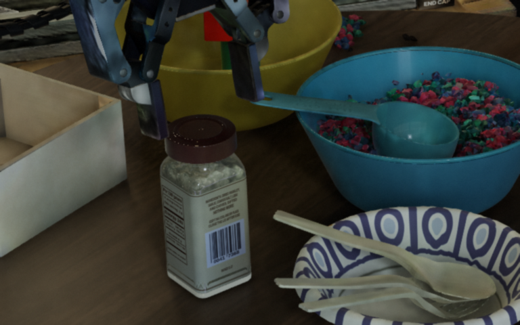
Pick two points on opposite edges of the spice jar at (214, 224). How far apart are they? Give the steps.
True span ≈ 5.4 cm
Endpoints: (163, 228), (248, 223)
Span in the image = sqrt((248 - 163)^2 + (228 - 223)^2) = 85 px
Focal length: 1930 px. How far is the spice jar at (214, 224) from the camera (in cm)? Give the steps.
Depth = focal length * true span / span in the image = 1930 * 5.4 / 85 = 122.6 cm
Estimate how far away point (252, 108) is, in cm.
139.6
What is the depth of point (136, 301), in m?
1.220
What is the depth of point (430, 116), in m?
1.327
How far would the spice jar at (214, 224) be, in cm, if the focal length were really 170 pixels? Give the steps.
Depth = focal length * true span / span in the image = 170 * 5.4 / 85 = 10.8 cm
